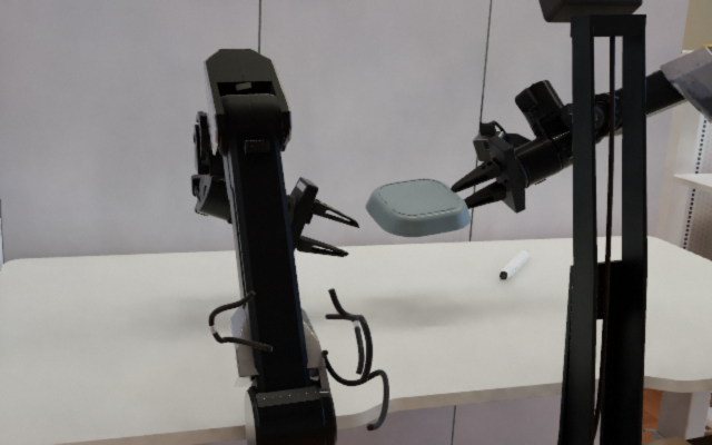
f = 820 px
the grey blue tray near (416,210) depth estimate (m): 1.086
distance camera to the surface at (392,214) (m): 1.080
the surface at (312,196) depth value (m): 1.056
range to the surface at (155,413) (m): 0.825
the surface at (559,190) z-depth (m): 1.550
